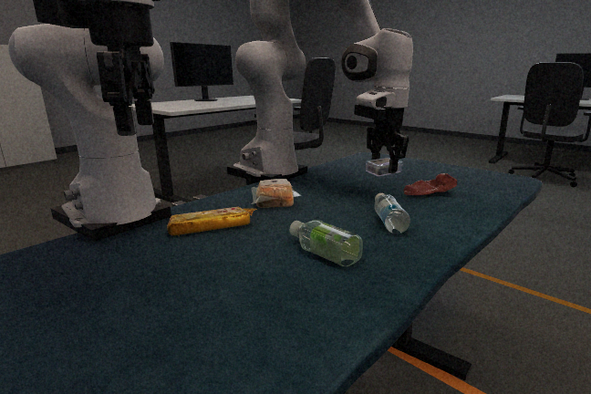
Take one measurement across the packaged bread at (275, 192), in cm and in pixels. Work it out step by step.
Physical size ≈ 11.5 cm
Edge pixels: (252, 194), (296, 192)
Size in the image = √((296 - 252)² + (194 - 192)²) = 44 px
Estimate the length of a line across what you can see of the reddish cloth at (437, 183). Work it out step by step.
Physical size ≈ 14.8 cm
Edge pixels: (404, 189), (456, 180)
Size in the image = √((456 - 404)² + (189 - 180)²) = 53 px
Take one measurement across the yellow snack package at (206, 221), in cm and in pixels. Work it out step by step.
Physical size ≈ 17.0 cm
Edge pixels: (167, 227), (249, 216)
Size in the image = √((249 - 167)² + (227 - 216)²) = 83 px
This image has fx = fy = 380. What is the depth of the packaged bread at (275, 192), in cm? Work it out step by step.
Depth = focal length × physical size / size in the image = 380 × 11.5 / 44 = 99.3 cm
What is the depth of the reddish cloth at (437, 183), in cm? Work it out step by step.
Depth = focal length × physical size / size in the image = 380 × 14.8 / 53 = 106.1 cm
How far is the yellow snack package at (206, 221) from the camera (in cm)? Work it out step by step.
Depth = focal length × physical size / size in the image = 380 × 17.0 / 83 = 77.8 cm
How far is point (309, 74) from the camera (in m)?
2.794
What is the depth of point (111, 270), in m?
0.669
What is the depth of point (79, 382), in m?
0.435
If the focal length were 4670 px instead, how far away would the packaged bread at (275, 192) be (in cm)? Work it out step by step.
Depth = focal length × physical size / size in the image = 4670 × 11.5 / 44 = 1220.6 cm
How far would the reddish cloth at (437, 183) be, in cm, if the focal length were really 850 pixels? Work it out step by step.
Depth = focal length × physical size / size in the image = 850 × 14.8 / 53 = 237.4 cm
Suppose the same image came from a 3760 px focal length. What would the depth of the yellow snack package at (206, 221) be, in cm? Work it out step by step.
Depth = focal length × physical size / size in the image = 3760 × 17.0 / 83 = 770.1 cm
